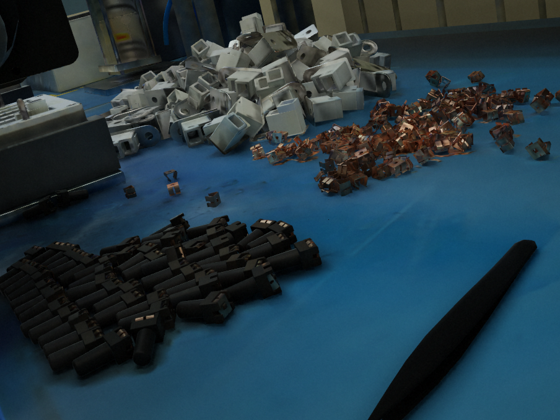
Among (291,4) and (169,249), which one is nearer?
(169,249)

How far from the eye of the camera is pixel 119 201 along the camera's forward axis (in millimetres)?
432

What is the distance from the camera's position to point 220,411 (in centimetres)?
19.6

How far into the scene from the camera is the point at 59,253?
1.110 ft

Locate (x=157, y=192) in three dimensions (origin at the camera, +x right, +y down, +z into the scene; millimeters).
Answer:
(-80, -12, 431)

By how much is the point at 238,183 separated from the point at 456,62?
0.939 ft

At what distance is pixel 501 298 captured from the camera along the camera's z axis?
0.218 metres

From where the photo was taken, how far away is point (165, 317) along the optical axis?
25.1 cm

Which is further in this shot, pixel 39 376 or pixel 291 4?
pixel 291 4

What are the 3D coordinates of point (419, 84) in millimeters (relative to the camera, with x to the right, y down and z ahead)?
(113, -103, 550)

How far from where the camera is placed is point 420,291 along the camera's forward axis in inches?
9.34

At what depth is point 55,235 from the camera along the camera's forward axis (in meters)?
0.393

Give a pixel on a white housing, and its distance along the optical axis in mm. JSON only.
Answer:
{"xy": [234, 134], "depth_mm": 470}

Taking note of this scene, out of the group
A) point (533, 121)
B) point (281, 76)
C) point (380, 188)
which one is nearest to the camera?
point (380, 188)

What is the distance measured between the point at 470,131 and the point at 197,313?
8.82 inches

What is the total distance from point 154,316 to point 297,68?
1.178 feet

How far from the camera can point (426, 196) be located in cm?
31.9

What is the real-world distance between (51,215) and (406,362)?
315mm
